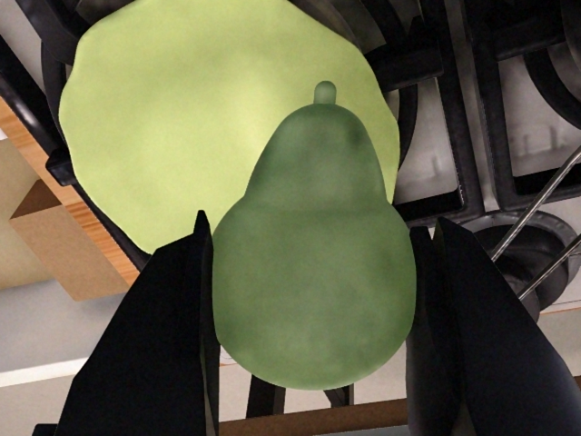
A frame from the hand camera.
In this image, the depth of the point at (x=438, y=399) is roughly 7.5 centimeters.
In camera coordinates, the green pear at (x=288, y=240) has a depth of 8.7 centimeters.
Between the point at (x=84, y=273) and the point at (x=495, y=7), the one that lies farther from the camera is the point at (x=84, y=273).
